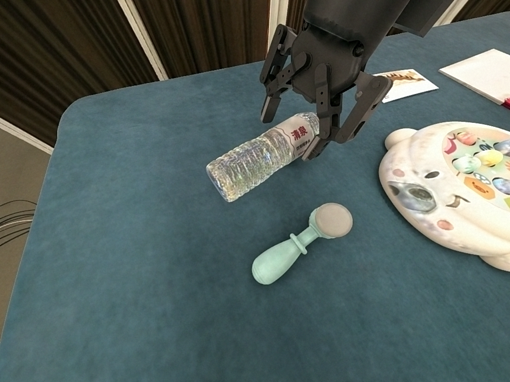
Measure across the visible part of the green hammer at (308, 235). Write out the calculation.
True size ≈ 12.2 cm
Opposite edges: (252, 273), (348, 210)
Apparent size = √((348 - 252)² + (273 - 210)²) = 115 px
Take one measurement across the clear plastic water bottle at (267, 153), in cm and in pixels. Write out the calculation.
True size ≈ 5.5 cm
Opposite edges: (257, 137), (277, 170)
Apparent size = √((277 - 257)² + (170 - 137)²) = 39 px
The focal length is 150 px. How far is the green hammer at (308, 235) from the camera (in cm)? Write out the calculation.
Distance from the camera = focal length · true size / apparent size = 150 · 12.2 / 115 = 15.9 cm
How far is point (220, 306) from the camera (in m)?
0.179
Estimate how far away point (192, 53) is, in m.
0.643
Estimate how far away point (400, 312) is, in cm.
17.5
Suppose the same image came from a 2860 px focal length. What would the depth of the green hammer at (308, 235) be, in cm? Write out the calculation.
Distance from the camera = focal length · true size / apparent size = 2860 · 12.2 / 115 = 303.4 cm
